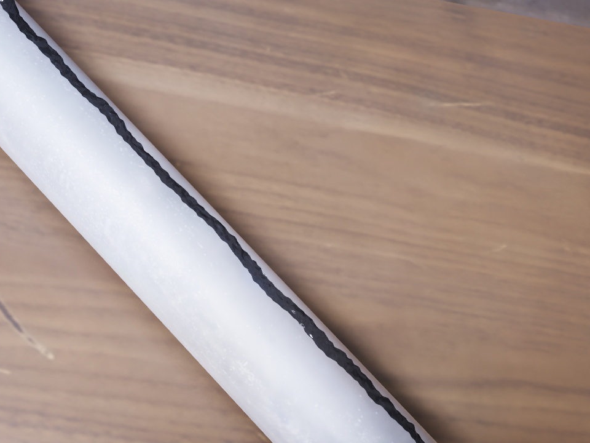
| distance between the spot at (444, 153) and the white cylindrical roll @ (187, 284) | 15.0 cm. |
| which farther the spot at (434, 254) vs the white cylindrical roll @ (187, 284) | The spot at (434, 254). |
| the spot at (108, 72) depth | 38.9 cm. |
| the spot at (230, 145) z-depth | 38.9 cm. |
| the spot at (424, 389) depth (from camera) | 36.9 cm. |
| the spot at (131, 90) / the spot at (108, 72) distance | 1.3 cm. |
